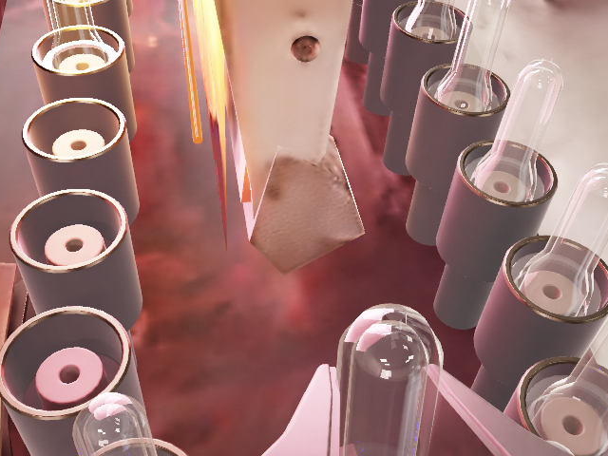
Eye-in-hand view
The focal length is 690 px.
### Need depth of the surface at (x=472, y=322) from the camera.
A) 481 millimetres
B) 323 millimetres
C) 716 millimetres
B)

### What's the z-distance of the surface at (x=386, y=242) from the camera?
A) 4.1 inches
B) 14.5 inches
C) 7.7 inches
B)

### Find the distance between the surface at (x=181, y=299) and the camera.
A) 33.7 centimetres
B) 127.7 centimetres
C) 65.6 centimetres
A)

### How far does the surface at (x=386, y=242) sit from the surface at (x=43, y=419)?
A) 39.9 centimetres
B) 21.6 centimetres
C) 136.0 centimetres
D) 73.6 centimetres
B)

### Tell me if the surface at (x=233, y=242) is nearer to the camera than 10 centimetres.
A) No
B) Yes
A)

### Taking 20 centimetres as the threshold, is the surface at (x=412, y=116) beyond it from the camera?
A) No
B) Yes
B)

